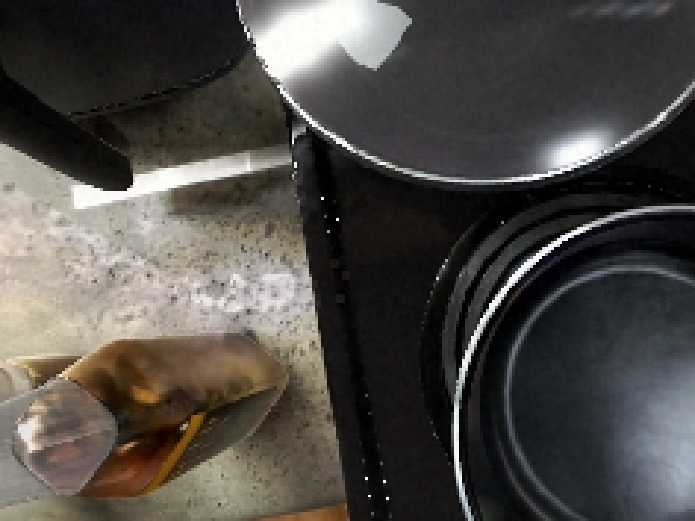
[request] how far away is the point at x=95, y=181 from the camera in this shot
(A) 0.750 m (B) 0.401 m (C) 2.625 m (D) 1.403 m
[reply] B
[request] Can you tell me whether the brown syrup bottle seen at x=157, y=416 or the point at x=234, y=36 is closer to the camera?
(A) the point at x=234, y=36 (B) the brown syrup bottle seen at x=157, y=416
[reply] B
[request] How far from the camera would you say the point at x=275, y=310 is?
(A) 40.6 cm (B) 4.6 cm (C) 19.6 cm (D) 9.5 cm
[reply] A
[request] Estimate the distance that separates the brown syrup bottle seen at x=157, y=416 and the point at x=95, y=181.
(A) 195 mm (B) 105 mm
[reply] A
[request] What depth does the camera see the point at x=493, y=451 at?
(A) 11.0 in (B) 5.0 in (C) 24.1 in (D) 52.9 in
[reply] A
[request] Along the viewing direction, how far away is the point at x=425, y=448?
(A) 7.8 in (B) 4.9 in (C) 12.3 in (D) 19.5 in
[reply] C
